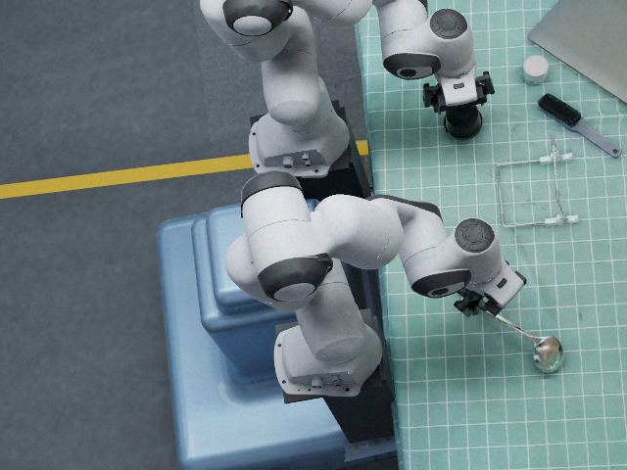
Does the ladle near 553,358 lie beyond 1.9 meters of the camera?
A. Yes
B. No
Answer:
A.
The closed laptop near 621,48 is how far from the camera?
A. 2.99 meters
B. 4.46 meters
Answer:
A.
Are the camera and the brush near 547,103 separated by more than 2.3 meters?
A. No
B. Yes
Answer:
B.
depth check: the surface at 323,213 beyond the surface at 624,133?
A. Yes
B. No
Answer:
B.
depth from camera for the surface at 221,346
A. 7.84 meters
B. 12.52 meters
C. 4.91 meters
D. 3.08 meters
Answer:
D.
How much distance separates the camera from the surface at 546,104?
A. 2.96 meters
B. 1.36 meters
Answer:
A.
